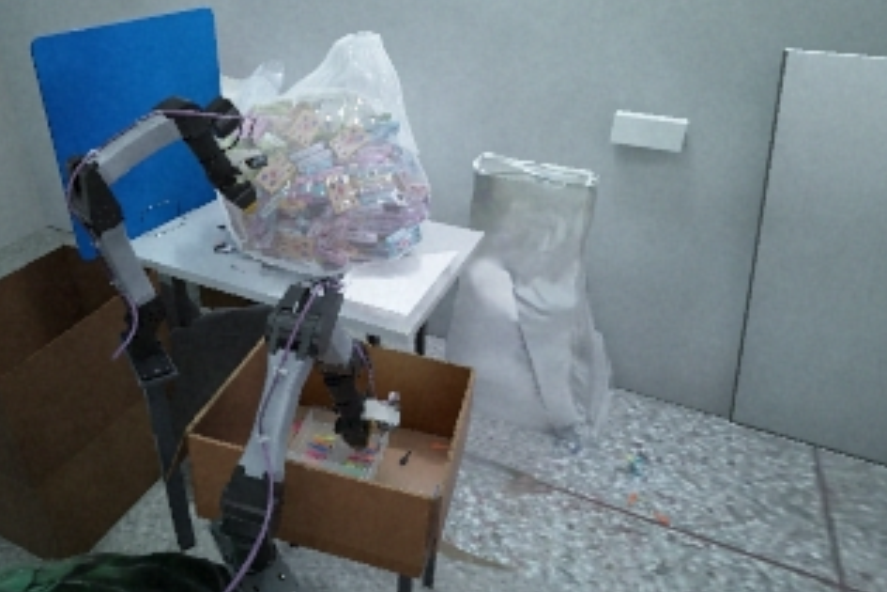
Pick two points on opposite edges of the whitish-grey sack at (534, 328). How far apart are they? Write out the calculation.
True span ~ 86.1 cm
Edge pixels: (520, 424), (560, 166)
Span in the image = sqrt((560 - 520)**2 + (424 - 166)**2) = 261 px
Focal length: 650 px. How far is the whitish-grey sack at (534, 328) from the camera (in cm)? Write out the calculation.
Depth = focal length * true span / span in the image = 650 * 86.1 / 261 = 214.4 cm
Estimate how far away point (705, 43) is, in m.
1.775
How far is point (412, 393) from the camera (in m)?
1.464
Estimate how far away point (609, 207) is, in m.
2.102
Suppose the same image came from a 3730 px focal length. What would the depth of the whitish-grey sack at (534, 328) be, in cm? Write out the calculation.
Depth = focal length * true span / span in the image = 3730 * 86.1 / 261 = 1230.5 cm
